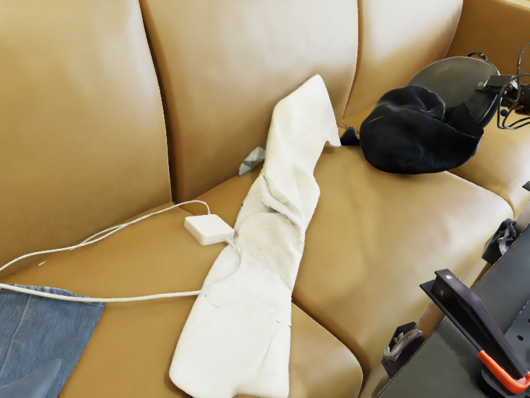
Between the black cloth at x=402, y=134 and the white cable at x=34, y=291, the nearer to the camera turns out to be the white cable.
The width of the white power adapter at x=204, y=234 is 8.0 centimetres.
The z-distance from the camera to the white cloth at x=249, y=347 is 62.2 centimetres.
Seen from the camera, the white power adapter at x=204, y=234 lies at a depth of 81.0 centimetres.
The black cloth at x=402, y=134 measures 24.5 centimetres across.
